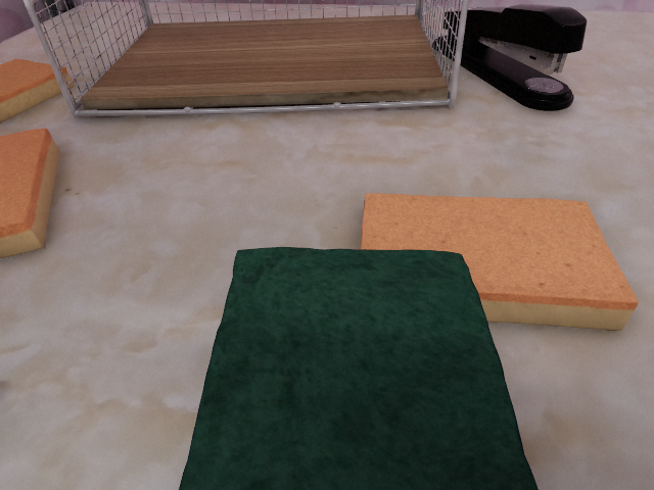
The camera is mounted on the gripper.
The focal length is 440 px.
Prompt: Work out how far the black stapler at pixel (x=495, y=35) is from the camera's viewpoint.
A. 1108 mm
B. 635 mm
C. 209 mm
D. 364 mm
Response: D

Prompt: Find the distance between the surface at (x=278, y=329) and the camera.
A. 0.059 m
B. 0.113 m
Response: B

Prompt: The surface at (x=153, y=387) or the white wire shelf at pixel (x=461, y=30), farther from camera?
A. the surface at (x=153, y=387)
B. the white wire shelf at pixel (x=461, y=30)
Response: B

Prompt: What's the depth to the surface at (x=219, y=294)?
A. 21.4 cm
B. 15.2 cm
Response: A

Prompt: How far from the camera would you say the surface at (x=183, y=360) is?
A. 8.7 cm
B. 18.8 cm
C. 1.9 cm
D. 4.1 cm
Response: B

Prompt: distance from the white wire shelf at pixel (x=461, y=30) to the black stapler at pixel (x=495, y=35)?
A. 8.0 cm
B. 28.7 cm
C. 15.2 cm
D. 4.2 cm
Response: A

